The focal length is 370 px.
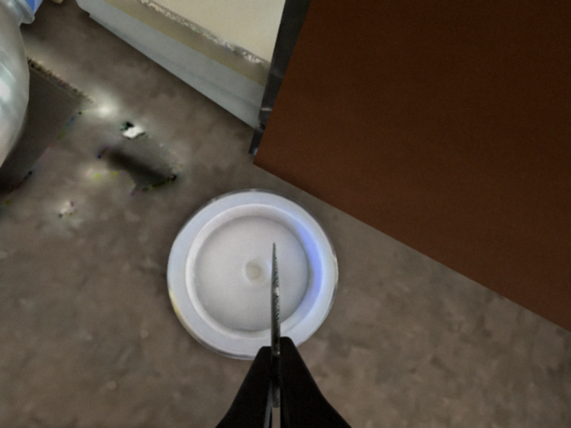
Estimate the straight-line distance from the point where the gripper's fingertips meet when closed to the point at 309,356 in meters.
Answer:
0.075

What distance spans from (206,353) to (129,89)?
13.8 centimetres

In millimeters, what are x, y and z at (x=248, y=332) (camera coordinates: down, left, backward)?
(54, 17, -168)

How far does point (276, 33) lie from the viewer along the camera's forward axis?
15.3cm

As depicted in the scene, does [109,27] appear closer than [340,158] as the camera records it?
No

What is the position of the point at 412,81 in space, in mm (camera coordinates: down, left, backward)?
(-36, -35, -101)

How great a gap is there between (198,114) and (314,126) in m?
0.082

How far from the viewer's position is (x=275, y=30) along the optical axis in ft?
0.504

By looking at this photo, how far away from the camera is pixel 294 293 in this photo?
0.178m

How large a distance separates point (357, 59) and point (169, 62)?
12.7cm

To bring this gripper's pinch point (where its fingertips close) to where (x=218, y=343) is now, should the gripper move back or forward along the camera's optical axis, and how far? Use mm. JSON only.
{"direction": "forward", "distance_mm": 46}

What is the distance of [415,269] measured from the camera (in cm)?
20.3

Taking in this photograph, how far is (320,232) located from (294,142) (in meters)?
0.047

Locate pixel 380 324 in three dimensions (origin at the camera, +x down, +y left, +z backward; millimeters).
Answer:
(57, -49, -190)

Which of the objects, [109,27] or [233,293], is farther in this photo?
[109,27]

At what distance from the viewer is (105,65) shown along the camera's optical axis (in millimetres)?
191

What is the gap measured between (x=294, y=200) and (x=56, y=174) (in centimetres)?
11.3

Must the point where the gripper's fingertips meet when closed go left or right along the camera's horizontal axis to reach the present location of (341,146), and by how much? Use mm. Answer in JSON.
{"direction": "right", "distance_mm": 25}

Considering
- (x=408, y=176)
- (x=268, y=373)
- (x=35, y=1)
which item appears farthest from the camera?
(x=35, y=1)

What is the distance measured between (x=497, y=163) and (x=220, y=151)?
12.9 cm

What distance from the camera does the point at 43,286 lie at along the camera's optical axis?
16.0cm

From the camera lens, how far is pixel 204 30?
15.0cm

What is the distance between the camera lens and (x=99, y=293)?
0.164 meters

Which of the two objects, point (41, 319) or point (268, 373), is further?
point (41, 319)

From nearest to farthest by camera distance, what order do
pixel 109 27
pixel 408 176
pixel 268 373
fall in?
pixel 268 373
pixel 408 176
pixel 109 27

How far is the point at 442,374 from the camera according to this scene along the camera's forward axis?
191 millimetres

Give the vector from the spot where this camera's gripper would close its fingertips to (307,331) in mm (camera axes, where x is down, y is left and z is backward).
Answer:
(10, -13, -55)
